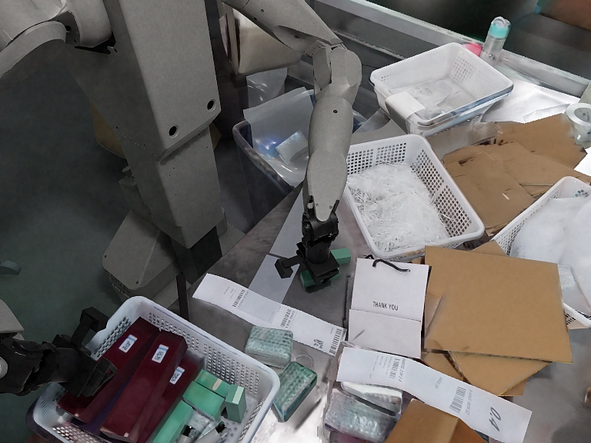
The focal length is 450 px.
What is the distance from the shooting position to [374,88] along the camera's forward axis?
151.4 cm

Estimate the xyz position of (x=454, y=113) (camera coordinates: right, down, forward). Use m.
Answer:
(0.501, -0.341, 1.405)

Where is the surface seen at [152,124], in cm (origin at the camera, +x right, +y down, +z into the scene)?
(-31.2, -21.1, 97.5)

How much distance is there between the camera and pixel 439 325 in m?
0.96

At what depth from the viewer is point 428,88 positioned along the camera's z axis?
1636 mm

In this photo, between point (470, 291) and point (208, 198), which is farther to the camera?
point (208, 198)

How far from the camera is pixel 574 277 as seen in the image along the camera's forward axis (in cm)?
105.7

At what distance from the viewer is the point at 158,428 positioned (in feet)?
2.93

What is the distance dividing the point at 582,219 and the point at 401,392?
26.51 inches

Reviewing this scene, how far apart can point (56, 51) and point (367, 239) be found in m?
0.77

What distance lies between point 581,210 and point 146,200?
3.911 feet

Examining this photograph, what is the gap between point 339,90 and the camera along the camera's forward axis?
1.07 meters

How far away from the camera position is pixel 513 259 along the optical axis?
3.431ft

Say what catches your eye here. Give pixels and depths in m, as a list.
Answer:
- pale grey strip (268, 279): 1.162 m
- dark red box (140, 385): 0.881 m
- white label strip (407, 378): 0.867 m
- white paper gift bag (395, 287): 0.992 m
- white basket (468, 68): 1.630 m

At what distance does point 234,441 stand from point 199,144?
727 mm

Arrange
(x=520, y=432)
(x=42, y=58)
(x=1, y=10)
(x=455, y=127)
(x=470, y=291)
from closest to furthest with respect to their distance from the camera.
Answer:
(x=1, y=10) → (x=42, y=58) → (x=520, y=432) → (x=470, y=291) → (x=455, y=127)

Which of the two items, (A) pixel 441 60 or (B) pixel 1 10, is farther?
(A) pixel 441 60

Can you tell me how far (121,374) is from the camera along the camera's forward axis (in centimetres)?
91.0
